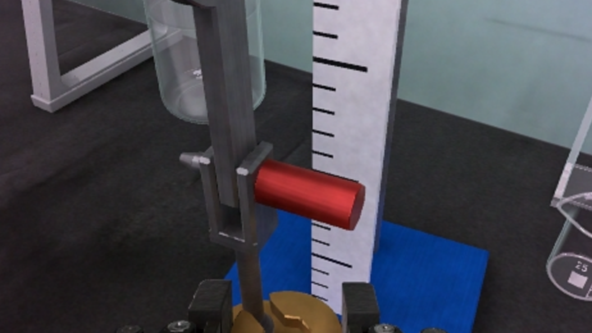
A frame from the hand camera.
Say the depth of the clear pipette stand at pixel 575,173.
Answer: About 35.5 cm
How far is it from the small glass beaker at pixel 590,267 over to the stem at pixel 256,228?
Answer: About 22.2 cm
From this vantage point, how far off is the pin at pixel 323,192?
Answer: About 10.9 cm
